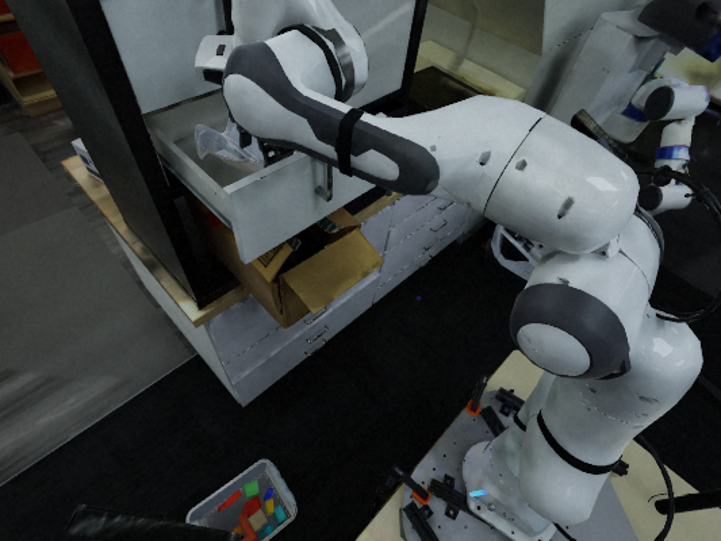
[request] checking depth order, the white drawer at (394, 252) or the counter drawer at (451, 236) nearer the camera?
1) the counter drawer 2) the white drawer
[reply] 2
[request] Between the point at (557, 22) and the point at (489, 288), which is nearer the lens?
1) the point at (557, 22) 2) the point at (489, 288)
[reply] 1
[request] Looking at this photo, is the point at (179, 241) farther from the camera than the point at (398, 398)?
1) Yes 2) No
[reply] 2
[request] Is the camera closer to the point at (384, 445) than to the point at (459, 344)?
1) Yes 2) No
[reply] 1
